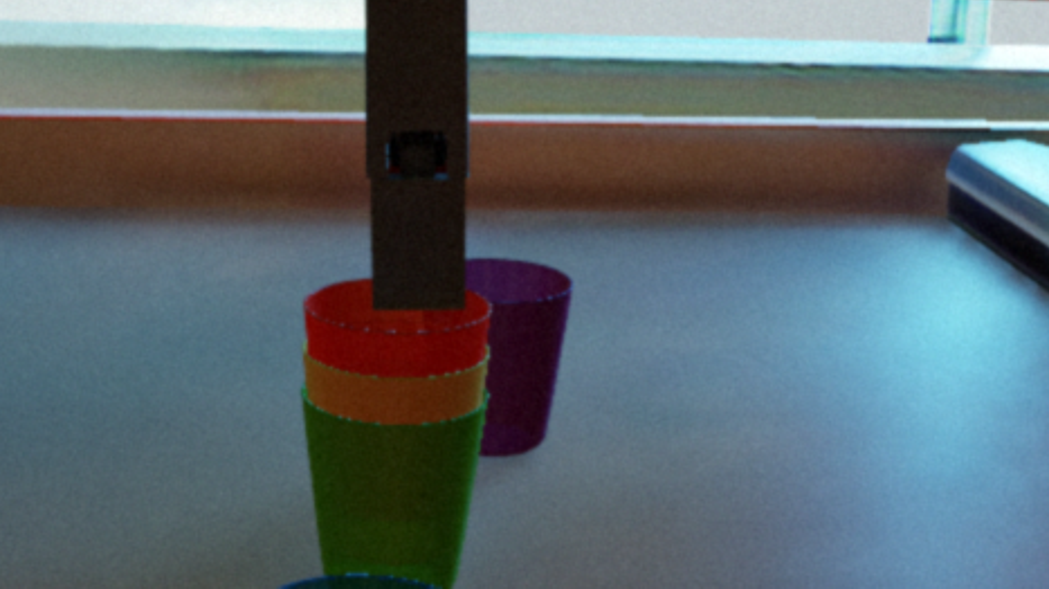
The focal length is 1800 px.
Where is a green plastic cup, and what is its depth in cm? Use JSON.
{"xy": [396, 479], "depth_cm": 71.6}
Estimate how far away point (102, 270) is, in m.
1.21
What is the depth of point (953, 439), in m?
0.94
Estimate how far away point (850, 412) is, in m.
0.98
